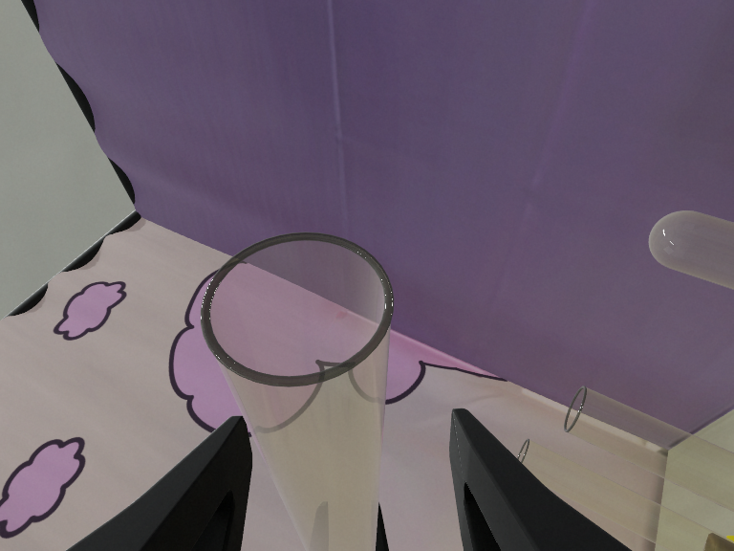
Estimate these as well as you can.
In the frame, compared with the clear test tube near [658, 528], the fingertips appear higher.
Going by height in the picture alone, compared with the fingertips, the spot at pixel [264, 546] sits lower.
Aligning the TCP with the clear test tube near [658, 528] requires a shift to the right.
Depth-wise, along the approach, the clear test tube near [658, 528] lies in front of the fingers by 0.073 m.
